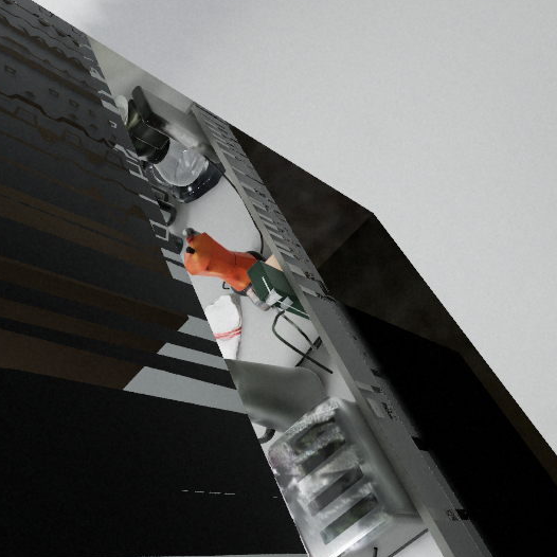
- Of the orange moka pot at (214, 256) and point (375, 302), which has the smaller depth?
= orange moka pot at (214, 256)
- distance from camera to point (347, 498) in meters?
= 1.2
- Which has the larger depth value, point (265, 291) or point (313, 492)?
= point (265, 291)
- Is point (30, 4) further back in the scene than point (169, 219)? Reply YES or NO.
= NO
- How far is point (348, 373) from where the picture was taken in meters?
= 1.4
